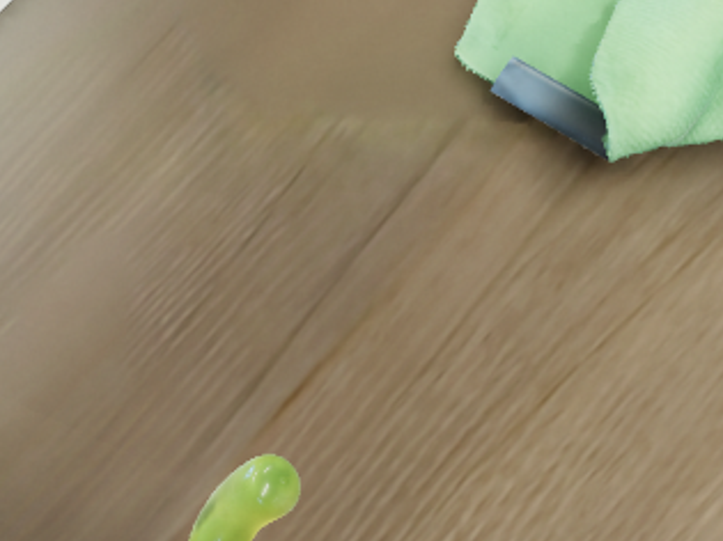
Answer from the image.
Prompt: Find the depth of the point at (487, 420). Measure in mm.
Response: It's roughly 330 mm from the lens.

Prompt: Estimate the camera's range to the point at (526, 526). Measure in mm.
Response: Roughly 319 mm from the viewpoint.

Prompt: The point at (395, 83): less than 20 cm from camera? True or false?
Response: False.

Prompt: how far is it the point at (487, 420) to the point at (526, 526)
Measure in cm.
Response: I'd say 2.9 cm.

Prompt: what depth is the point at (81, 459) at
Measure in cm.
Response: 33.3 cm.

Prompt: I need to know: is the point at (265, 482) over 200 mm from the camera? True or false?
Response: False.

